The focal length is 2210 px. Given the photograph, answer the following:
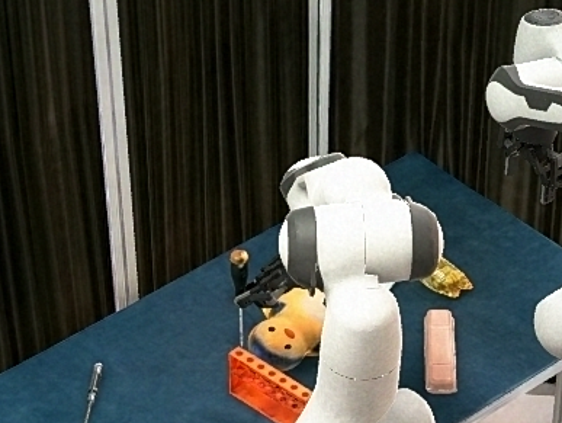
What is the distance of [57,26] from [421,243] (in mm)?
958

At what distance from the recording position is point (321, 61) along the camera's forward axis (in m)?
4.161

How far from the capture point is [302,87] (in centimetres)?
417.8

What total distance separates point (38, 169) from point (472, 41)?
2.897 ft

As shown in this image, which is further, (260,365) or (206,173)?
(206,173)

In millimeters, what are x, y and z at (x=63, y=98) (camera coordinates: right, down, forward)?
(-366, -190, 3720)

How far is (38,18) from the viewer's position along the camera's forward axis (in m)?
3.593

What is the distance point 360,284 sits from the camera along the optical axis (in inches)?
115.41

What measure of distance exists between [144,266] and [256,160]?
0.302m

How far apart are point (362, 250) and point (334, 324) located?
10.5 centimetres

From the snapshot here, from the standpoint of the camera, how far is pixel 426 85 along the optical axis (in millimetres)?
4190

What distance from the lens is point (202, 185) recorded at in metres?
4.093

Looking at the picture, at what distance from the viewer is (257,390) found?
3715mm

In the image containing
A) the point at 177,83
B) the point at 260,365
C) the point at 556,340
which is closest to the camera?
the point at 556,340

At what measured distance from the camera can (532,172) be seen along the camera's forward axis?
4289mm

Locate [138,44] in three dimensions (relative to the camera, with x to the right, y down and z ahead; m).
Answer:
(-0.243, -0.286, 3.787)

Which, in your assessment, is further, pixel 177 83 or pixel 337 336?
pixel 177 83
